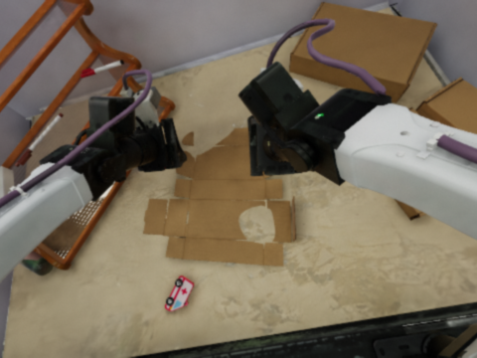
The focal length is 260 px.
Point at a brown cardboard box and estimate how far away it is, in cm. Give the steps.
Pixel: (216, 181)
Opposite edges: (215, 261), (225, 138)
Size in the image = √((225 - 215)² + (261 - 138)²) = 123 px
Real size ≈ 30.0 cm
Distance from the camera = focal length × real size / size in the image = 260 × 30.0 / 123 = 63.4 cm
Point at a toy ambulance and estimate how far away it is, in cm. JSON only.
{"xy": [176, 302], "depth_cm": 52.3}
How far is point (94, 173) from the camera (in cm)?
34.1
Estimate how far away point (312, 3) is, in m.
0.674
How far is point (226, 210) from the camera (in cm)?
59.0
